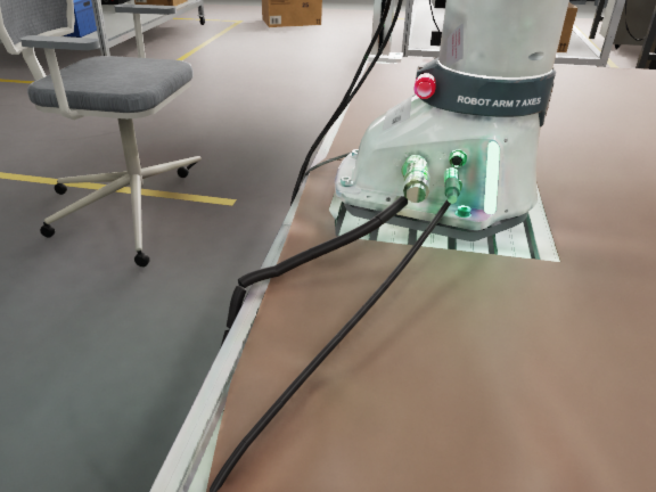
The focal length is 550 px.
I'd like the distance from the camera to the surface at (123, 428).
In camera coordinates, the surface at (123, 428) has a depth of 49.5 inches.

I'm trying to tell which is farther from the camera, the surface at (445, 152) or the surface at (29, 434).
In this photo, of the surface at (445, 152) and the surface at (29, 434), the more distant one is the surface at (29, 434).

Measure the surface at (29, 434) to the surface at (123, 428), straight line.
The surface at (123, 428) lies at a distance from the surface at (29, 434) of about 8.4 inches.

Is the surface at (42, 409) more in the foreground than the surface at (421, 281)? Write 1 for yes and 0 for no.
0

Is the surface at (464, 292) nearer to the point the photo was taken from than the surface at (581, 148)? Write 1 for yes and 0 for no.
1

